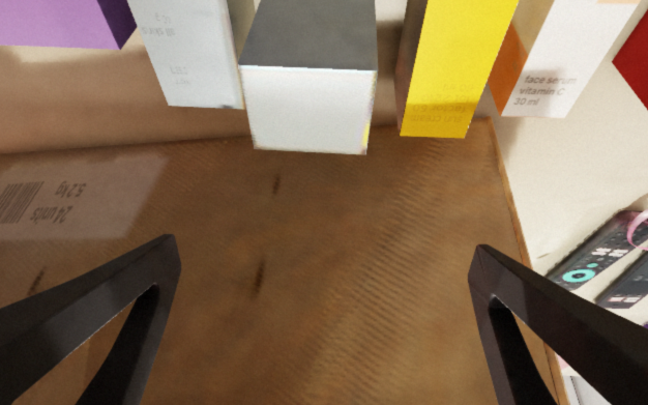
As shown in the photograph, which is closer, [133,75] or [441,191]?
[441,191]

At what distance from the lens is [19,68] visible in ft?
0.921

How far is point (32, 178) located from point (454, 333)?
369 millimetres

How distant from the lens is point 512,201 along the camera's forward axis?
0.240m

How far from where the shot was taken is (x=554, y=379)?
181 mm

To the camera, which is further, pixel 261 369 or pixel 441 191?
pixel 441 191

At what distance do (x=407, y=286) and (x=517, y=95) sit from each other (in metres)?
0.132

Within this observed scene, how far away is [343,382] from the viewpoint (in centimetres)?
19.2

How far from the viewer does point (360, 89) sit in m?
0.143

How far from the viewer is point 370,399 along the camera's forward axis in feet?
0.610

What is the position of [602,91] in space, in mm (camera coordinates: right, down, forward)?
(200, -80, 267)

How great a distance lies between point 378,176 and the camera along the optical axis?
271 mm

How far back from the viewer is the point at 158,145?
333 mm

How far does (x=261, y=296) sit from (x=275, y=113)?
0.393 feet

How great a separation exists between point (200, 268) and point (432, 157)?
0.180 m

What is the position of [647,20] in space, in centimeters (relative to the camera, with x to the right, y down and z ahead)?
(19.1, -10.8, 21.8)

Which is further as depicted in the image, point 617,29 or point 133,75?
point 133,75
